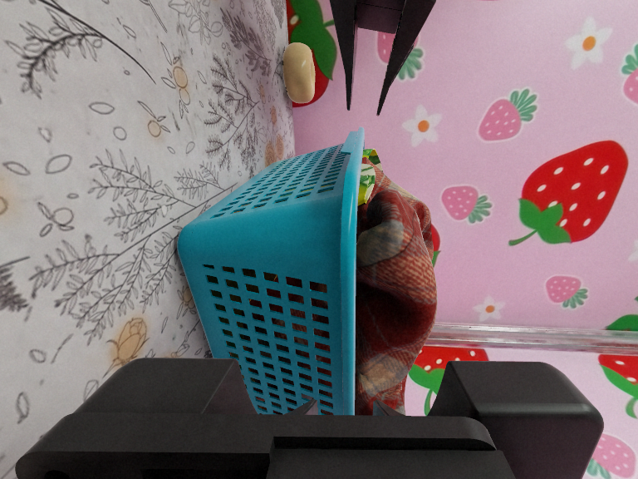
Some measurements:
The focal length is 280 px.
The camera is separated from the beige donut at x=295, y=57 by 35 cm.
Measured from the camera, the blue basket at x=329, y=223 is 13 cm away.
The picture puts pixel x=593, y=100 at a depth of 39 cm.
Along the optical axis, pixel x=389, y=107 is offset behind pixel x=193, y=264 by 28 cm.
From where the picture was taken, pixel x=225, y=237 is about 16 cm away.
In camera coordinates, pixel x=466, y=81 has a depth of 41 cm.
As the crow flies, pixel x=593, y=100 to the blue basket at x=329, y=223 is 54 cm.
